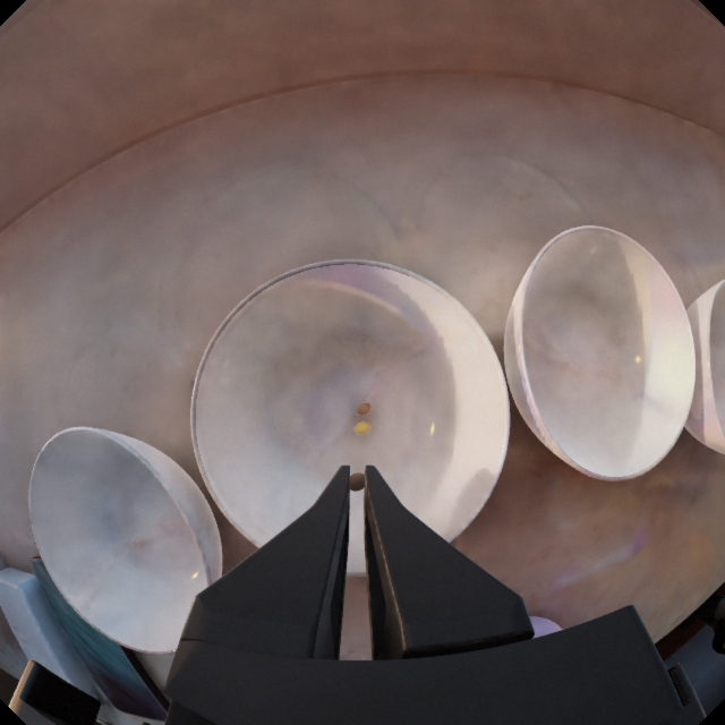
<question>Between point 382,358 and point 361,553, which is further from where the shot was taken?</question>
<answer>Point 382,358 is farther.</answer>
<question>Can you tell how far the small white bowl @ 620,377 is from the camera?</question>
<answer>16.4 centimeters.</answer>
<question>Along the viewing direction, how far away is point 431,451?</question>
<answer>The depth is 15.7 centimeters.</answer>
